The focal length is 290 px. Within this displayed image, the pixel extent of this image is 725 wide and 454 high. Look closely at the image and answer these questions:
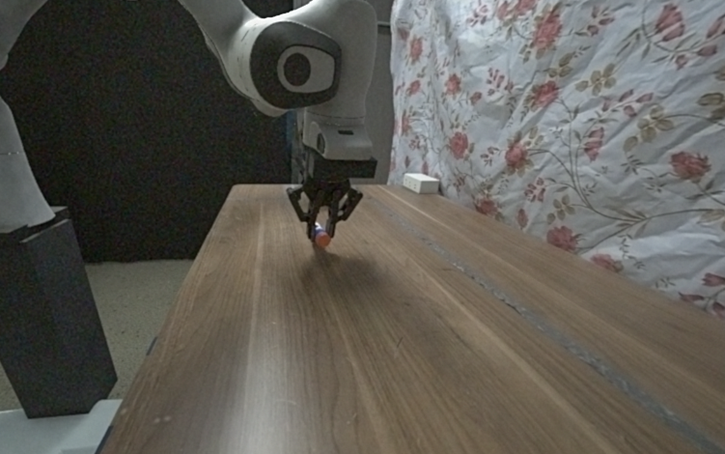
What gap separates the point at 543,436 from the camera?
0.26 metres

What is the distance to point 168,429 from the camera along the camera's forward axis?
0.20 m

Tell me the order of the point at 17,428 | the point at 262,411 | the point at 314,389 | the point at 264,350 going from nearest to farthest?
the point at 262,411 → the point at 314,389 → the point at 264,350 → the point at 17,428

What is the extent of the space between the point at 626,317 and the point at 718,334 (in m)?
0.09

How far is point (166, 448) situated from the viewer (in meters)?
0.19

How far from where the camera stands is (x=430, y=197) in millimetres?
1065

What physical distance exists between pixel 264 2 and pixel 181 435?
2261 millimetres

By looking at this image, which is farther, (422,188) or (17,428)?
(422,188)

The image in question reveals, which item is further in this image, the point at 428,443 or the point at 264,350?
the point at 264,350

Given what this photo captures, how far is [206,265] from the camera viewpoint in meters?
0.45

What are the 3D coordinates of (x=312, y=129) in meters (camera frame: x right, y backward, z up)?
(-0.079, -0.403, 0.133)

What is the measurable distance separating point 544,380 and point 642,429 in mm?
68

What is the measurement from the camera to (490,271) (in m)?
0.55

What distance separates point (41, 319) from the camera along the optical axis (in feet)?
1.63

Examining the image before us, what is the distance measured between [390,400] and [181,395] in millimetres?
190

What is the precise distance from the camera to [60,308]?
52.4 cm

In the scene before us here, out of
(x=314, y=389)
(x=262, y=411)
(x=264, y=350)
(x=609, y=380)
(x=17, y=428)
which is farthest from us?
(x=17, y=428)

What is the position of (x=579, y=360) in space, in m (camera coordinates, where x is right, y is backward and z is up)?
(0.224, -0.361, -0.148)

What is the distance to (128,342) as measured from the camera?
4.144 feet

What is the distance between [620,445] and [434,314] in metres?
0.19

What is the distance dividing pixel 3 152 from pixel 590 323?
99.3 cm

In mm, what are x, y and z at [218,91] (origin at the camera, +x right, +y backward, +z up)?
(-992, -1819, 896)

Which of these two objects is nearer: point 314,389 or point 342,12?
point 314,389
